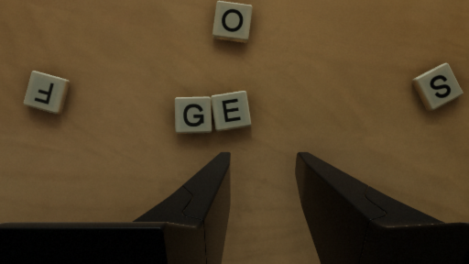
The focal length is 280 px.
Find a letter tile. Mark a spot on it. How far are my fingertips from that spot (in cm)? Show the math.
Where the fingertips would meet: at (263, 164), depth ≈ 11.2 cm
Letter tile: at (226, 27), depth ≈ 14.1 cm
Forward = object depth - fingertip depth = 14.1 - 11.2 = 2.9 cm
Right of the fingertips ≈ -1.6 cm
Down from the fingertips ≈ -6.6 cm
Total distance = √(forward² + right² + down²) = √(2.9² + (-1.6)² + (-6.6)²) = 7.4 cm
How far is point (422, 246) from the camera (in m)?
0.045
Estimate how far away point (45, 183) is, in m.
0.147
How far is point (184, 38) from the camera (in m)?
0.145
